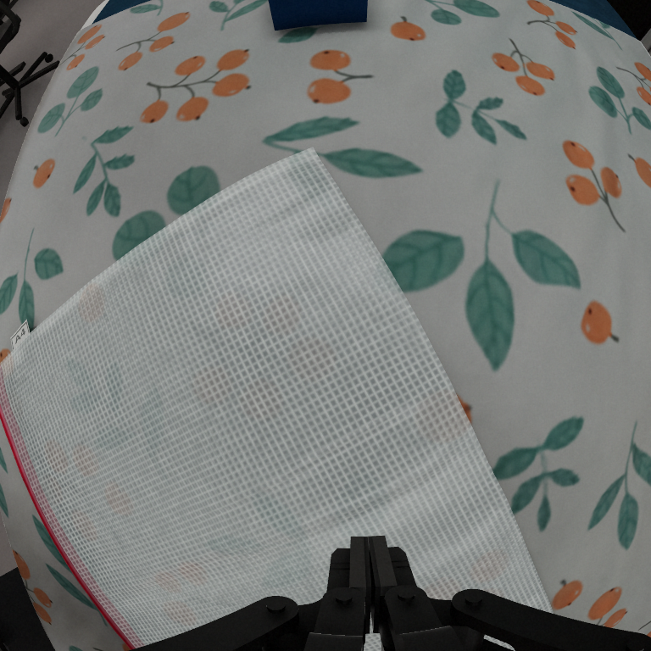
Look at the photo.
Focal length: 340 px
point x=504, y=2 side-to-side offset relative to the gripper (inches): right 5.0
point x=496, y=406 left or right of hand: right
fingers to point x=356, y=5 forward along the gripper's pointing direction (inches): 0.4
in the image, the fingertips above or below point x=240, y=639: above
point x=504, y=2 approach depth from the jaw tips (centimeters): 2.7
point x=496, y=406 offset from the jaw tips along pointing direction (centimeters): 2.8
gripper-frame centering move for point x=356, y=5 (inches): left 0.1, then up 11.9
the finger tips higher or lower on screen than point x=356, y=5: lower
